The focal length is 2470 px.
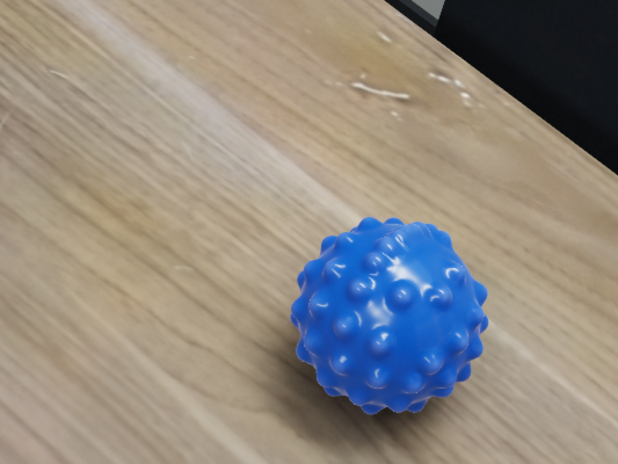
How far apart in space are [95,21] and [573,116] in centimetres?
40.2

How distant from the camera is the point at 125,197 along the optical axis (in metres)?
0.83

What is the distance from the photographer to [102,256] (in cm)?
80.7

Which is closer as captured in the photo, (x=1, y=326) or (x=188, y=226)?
(x=1, y=326)

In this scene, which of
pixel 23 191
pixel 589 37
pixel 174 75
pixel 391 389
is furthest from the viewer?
pixel 589 37

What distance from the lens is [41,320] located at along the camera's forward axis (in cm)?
78.1

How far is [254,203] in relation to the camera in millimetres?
840

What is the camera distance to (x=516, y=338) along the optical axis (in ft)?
2.69

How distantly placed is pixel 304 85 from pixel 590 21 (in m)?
0.34

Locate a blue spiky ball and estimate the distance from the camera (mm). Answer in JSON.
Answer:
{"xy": [392, 296], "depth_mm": 743}

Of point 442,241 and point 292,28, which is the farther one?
point 292,28

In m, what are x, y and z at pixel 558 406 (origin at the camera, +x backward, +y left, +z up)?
(-0.803, -0.081, -0.057)

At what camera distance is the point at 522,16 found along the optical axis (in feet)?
4.03

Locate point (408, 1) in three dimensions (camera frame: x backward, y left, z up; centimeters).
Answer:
(-220.2, -8.9, 20.5)

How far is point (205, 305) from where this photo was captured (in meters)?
0.80

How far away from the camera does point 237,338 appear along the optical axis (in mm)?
794

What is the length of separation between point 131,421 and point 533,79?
0.53 m

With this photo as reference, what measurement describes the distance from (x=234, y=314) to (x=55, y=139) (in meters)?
0.10
